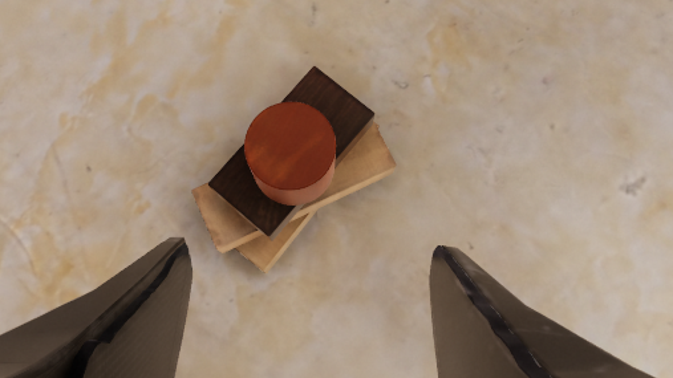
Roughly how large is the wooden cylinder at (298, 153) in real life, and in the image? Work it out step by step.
Real size ~ 2.9 cm
Edges: (245, 153), (335, 153)
Apparent size = 335 - 245 = 90 px
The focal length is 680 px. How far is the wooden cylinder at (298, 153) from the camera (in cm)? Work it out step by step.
Depth = focal length * real size / apparent size = 680 * 2.9 / 90 = 21.9 cm
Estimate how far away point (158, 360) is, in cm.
12.3
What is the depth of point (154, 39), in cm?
31.2
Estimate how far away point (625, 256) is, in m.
0.28
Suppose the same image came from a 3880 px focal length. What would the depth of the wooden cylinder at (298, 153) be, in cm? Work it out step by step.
Depth = focal length * real size / apparent size = 3880 * 2.9 / 90 = 125.0 cm
